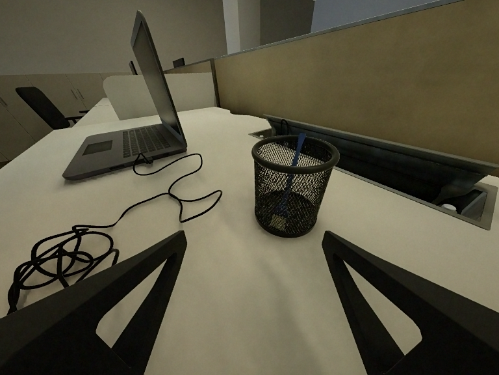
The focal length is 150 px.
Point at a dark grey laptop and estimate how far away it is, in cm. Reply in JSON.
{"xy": [121, 150], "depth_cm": 39.3}
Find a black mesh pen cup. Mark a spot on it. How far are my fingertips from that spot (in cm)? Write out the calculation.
Where the fingertips would meet: at (253, 238), depth: about 10.8 cm
Black mesh pen cup: at (312, 217), depth: about 16.9 cm
Forward = object depth - fingertip depth = 16.9 - 10.8 = 6.1 cm
Right of the fingertips: about 6.8 cm
Down from the fingertips: about -0.2 cm
Distance = sqrt(forward^2 + right^2 + down^2) = sqrt(6.1^2 + 6.8^2 + (-0.2)^2) = 9.1 cm
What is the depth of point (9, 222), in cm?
22.2
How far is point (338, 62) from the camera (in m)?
0.420
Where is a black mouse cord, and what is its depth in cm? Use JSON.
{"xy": [13, 297], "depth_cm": 13.0}
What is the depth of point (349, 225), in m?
0.193
